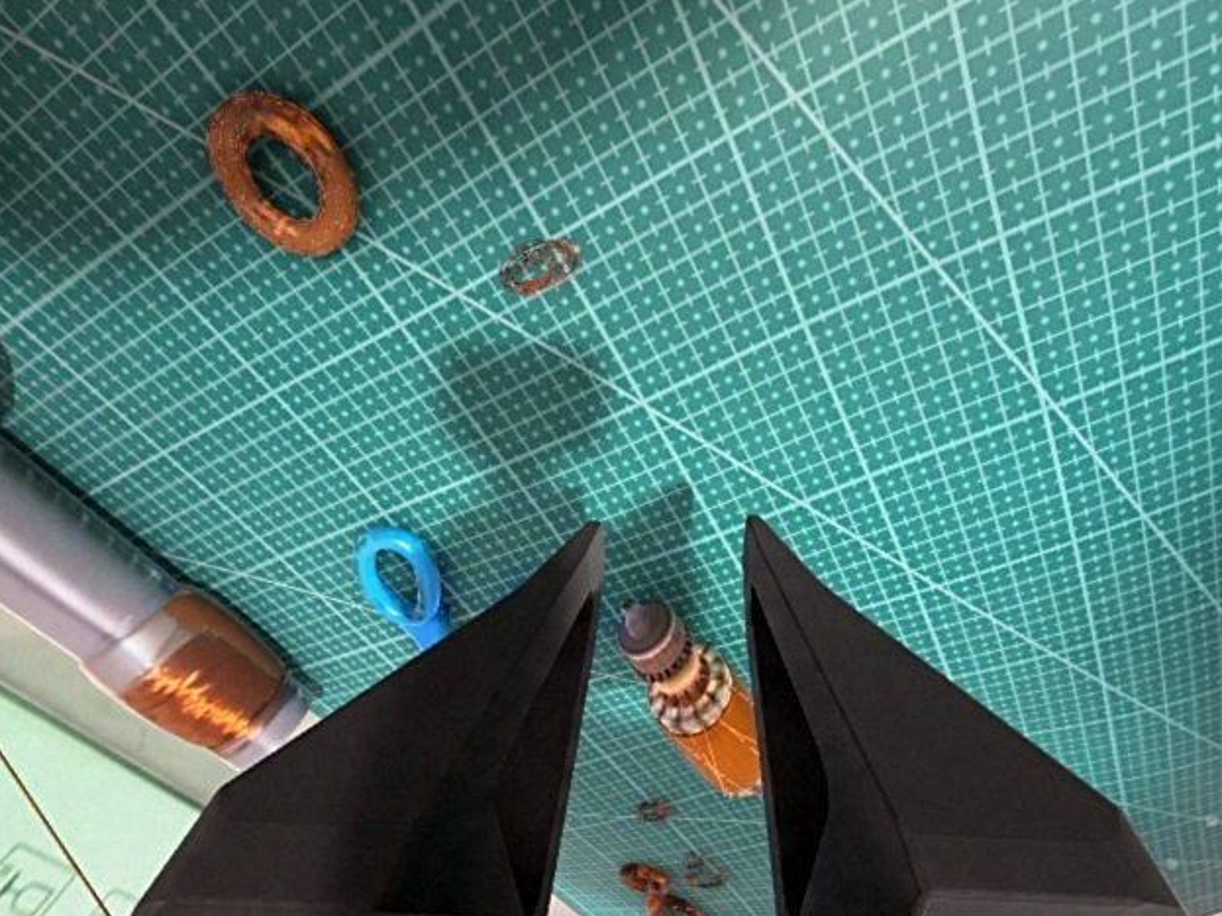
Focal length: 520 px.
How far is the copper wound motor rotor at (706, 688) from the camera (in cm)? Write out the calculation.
Real size ≈ 3.2 cm
Edges: (659, 724), (733, 669)
Apparent size = sqrt((733 - 659)^2 + (724 - 669)^2) = 92 px
Depth = focal length * real size / apparent size = 520 * 3.2 / 92 = 18.1 cm
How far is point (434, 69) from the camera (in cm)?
12.1
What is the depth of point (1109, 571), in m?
0.176
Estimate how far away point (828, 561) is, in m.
0.177
